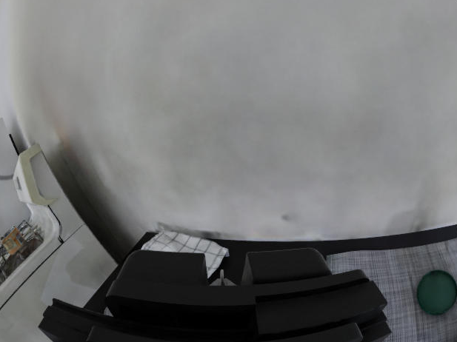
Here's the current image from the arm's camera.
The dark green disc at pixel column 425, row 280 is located thirty-seven centimetres from the end effector's fingertips.
